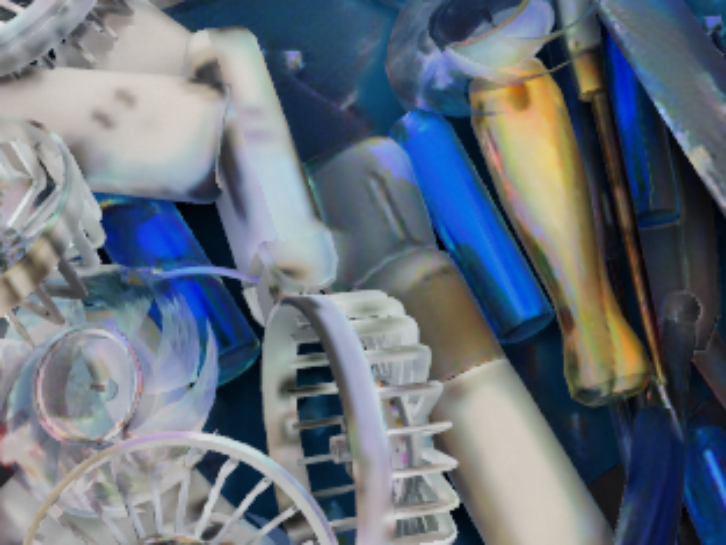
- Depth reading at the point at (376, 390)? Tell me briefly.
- Approximately 0.264 m.
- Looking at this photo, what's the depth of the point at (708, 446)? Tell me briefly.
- 0.294 m.
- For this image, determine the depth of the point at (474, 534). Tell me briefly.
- Close to 0.307 m.
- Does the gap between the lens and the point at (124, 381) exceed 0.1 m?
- Yep.
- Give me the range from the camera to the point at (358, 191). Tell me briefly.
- That's 0.309 m.
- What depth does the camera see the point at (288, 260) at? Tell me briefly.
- Roughly 0.297 m from the viewpoint.
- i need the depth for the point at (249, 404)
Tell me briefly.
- It's 0.326 m away.
